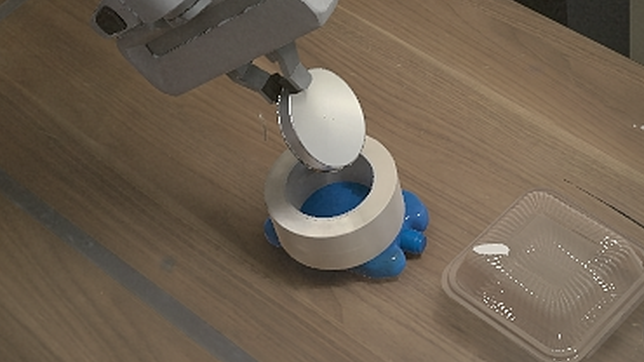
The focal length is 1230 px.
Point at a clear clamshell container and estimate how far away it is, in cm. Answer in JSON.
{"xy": [529, 277], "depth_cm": 96.7}
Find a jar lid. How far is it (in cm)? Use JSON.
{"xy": [317, 113], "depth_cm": 98.8}
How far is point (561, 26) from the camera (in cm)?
123.4
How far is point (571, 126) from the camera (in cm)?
115.2
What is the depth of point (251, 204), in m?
1.154
